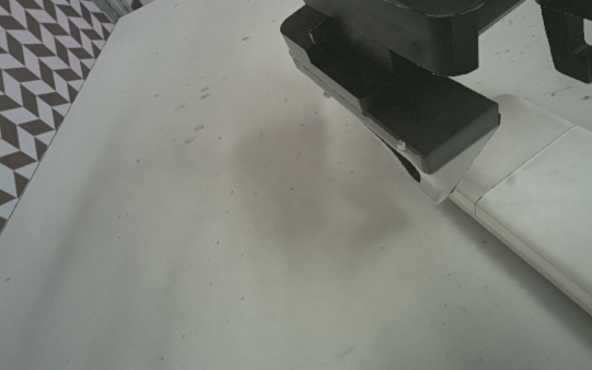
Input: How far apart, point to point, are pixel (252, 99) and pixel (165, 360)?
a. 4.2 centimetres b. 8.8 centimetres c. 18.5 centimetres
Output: c.
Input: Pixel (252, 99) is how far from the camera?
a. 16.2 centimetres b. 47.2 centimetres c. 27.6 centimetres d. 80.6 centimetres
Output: c.
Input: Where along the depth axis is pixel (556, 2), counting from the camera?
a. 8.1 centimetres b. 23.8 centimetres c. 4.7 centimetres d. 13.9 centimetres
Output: a.
